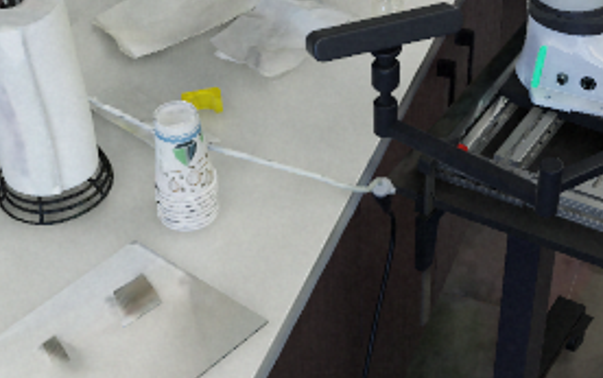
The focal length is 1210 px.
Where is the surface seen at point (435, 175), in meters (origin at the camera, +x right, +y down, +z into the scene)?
(0.195, -0.018, 1.811)

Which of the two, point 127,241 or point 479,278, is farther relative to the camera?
point 479,278

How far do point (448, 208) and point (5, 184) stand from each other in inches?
25.74

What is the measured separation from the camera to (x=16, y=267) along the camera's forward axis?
1650 mm

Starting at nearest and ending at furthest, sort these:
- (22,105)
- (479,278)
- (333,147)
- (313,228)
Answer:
1. (22,105)
2. (313,228)
3. (333,147)
4. (479,278)

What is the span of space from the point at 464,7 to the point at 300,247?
0.76 meters

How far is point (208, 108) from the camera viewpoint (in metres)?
1.90

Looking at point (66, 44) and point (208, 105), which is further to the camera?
point (208, 105)

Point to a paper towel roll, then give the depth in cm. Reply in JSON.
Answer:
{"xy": [27, 44], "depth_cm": 153.1}

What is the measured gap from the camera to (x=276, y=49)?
6.564ft

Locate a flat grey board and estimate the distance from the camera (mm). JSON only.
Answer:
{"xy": [121, 322], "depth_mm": 1556}

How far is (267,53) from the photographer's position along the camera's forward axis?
1.98 m

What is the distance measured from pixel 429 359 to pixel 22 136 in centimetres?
127.3

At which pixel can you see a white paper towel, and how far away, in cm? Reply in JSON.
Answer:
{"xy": [140, 25], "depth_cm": 208.1}

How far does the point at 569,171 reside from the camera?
4.339 ft

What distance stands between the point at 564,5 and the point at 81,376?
2.795ft

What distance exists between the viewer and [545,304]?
225.9cm

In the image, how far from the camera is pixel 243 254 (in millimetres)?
1648

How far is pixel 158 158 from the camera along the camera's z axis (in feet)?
5.36

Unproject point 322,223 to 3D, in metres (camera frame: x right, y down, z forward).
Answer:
(0.028, 0.049, 1.687)
